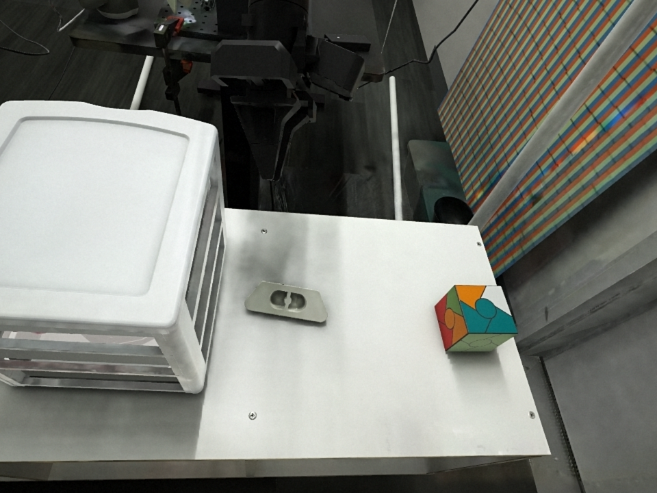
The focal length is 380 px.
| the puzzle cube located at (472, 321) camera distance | 41.1 cm |
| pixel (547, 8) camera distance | 117.1 cm |
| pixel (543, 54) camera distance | 116.5 cm |
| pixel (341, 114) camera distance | 192.3 cm |
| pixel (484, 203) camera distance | 86.0 cm |
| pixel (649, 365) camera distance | 98.9 cm |
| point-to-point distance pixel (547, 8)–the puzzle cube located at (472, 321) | 120.2 cm |
